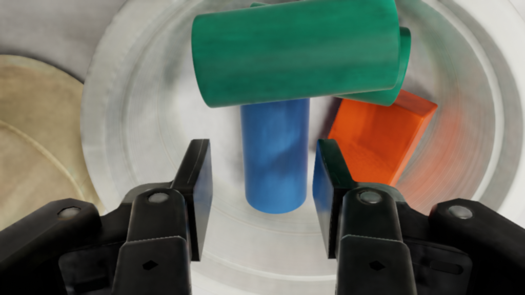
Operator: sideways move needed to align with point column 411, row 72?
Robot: right: 2.5 inches
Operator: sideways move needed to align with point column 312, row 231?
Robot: right: 1.0 inches
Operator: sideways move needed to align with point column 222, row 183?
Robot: left: 0.8 inches
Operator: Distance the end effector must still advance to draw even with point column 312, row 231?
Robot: around 1.7 inches
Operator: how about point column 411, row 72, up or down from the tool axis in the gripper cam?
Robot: up
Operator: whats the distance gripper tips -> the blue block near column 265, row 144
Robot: around 1.2 inches
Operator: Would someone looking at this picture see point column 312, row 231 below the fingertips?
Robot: yes
